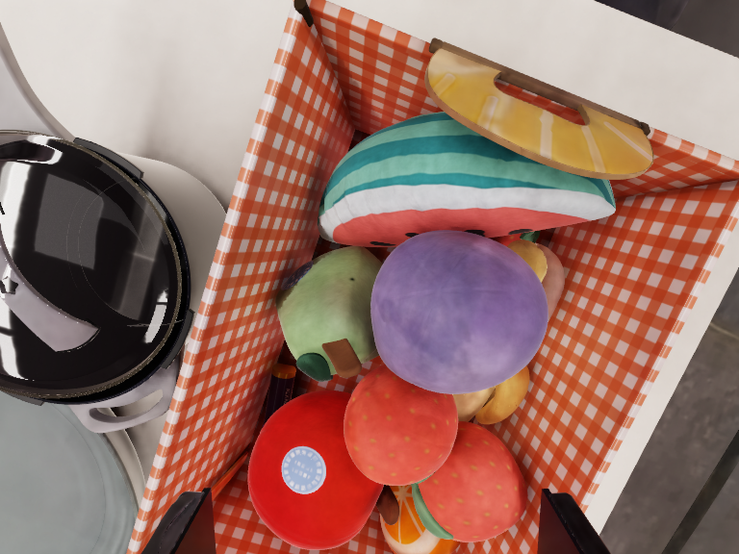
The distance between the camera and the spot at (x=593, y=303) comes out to 20.4 centimeters.
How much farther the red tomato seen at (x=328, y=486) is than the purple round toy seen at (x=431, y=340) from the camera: 5.0 centimeters.
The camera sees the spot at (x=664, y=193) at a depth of 18.5 centimeters.
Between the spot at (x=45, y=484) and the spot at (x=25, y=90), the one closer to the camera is the spot at (x=25, y=90).
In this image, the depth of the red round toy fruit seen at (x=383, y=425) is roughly 16.8 centimeters.
